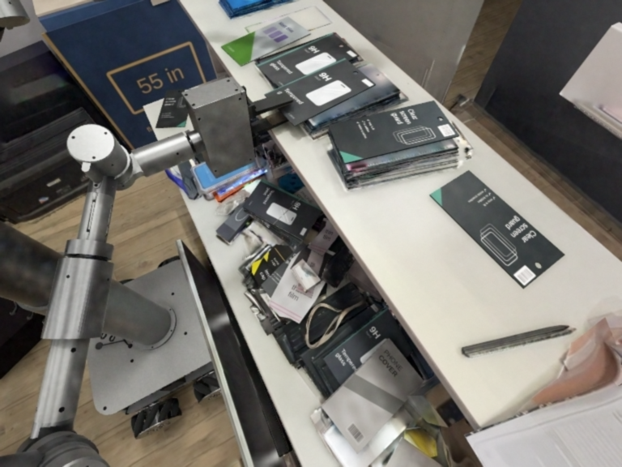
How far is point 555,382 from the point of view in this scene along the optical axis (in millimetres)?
358

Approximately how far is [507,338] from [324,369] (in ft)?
1.196

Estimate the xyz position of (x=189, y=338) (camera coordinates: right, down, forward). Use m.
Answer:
(-0.490, 0.422, 1.245)

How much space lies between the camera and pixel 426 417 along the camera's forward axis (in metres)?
0.588

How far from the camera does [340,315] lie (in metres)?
0.688

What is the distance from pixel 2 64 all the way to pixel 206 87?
1.724 m

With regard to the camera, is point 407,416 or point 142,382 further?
point 142,382

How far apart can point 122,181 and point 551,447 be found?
617mm

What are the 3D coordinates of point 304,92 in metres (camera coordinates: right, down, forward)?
(-0.011, -0.263, 0.578)

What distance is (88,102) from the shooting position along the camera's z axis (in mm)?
1747

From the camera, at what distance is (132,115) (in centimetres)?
182.2

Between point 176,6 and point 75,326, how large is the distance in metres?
1.746

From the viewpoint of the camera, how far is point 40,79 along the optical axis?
1.542 meters

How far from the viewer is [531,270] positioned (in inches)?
16.79

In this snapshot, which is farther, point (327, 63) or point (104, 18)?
point (104, 18)

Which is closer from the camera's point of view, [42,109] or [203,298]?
[203,298]

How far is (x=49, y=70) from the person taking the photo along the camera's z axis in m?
1.543

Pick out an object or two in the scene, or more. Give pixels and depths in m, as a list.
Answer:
- grey phone cover box [365,407]: 0.588 m
